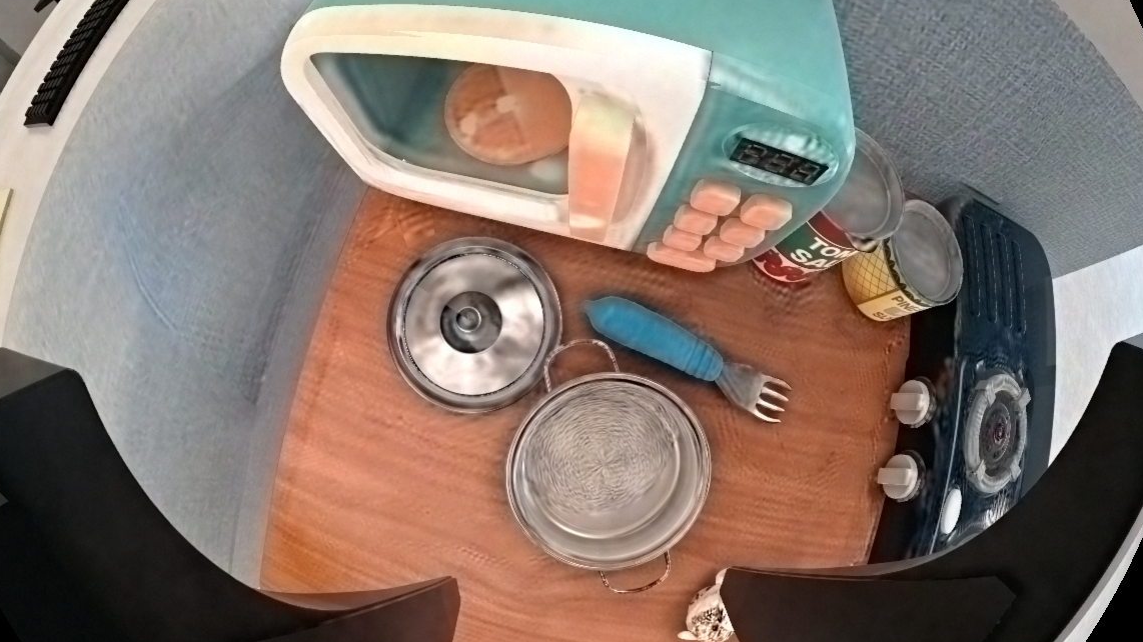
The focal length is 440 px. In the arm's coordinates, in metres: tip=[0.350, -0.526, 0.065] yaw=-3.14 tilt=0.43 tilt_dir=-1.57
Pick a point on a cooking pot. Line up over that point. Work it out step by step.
Cooking pot: at (622, 463)
Going straight down, the gripper lands at: (574, 495)
Offset right in the image ≈ 0.025 m
Offset up in the image ≈ 0.017 m
Image right, in the arm's axes = (cos(yaw), sin(yaw)) = (cos(-3.14), sin(-3.14)) = (-1.000, -0.002)
Image up, in the arm's axes = (-sin(yaw), cos(yaw)) = (0.002, -1.000)
Move = offset right × image right + offset up × image up = 0.025 × (-1.000, -0.002) + 0.017 × (0.002, -1.000) = (-0.025, -0.017) m
Goal = tip + move = (0.350, -0.526) + (-0.025, -0.017) = (0.325, -0.543) m
Distance to move = √((-0.025)² + (-0.017)²) = 0.030 m
Already lined up (within 0.02 m)? 0.030 ≥ 0.02, so no
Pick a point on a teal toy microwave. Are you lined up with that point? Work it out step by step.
Teal toy microwave: at (512, 73)
Going straight down, the gripper lands at: (574, 495)
Offset right in the image ≈ -0.025 m
Offset up in the image ≈ 0.155 m
Image right, in the arm's axes = (cos(yaw), sin(yaw)) = (cos(-3.14), sin(-3.14)) = (-1.000, -0.002)
Image up, in the arm's axes = (-sin(yaw), cos(yaw)) = (0.002, -1.000)
Move = offset right × image right + offset up × image up = -0.025 × (-1.000, -0.002) + 0.155 × (0.002, -1.000) = (0.025, -0.155) m
Goal = tip + move = (0.350, -0.526) + (0.025, -0.155) = (0.375, -0.681) m
Distance to move = √(0.025² + (-0.155)²) = 0.157 m
Lined up (within 0.02 m)? 0.157 ≥ 0.02, so no
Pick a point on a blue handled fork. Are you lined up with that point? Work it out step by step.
Blue handled fork: at (621, 313)
Going straight down, the gripper lands at: (574, 495)
Offset right in the image ≈ 0.023 m
Offset up in the image ≈ 0.097 m
Image right, in the arm's axes = (cos(yaw), sin(yaw)) = (cos(-3.14), sin(-3.14)) = (-1.000, -0.002)
Image up, in the arm's axes = (-sin(yaw), cos(yaw)) = (0.002, -1.000)
Move = offset right × image right + offset up × image up = 0.023 × (-1.000, -0.002) + 0.097 × (0.002, -1.000) = (-0.023, -0.097) m
Goal = tip + move = (0.350, -0.526) + (-0.023, -0.097) = (0.327, -0.623) m
Distance to move = √((-0.023)² + (-0.097)²) = 0.100 m
Lined up (within 0.02 m)? 0.100 ≥ 0.02, so no
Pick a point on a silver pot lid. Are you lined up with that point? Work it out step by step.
Silver pot lid: at (476, 297)
Going straight down, the gripper lands at: (574, 495)
Offset right in the image ≈ -0.053 m
Offset up in the image ≈ 0.107 m
Image right, in the arm's axes = (cos(yaw), sin(yaw)) = (cos(-3.14), sin(-3.14)) = (-1.000, -0.002)
Image up, in the arm's axes = (-sin(yaw), cos(yaw)) = (0.002, -1.000)
Move = offset right × image right + offset up × image up = -0.053 × (-1.000, -0.002) + 0.107 × (0.002, -1.000) = (0.053, -0.107) m
Goal = tip + move = (0.350, -0.526) + (0.053, -0.107) = (0.403, -0.633) m
Distance to move = √(0.053² + (-0.107)²) = 0.119 m
Lined up (within 0.02 m)? 0.119 ≥ 0.02, so no
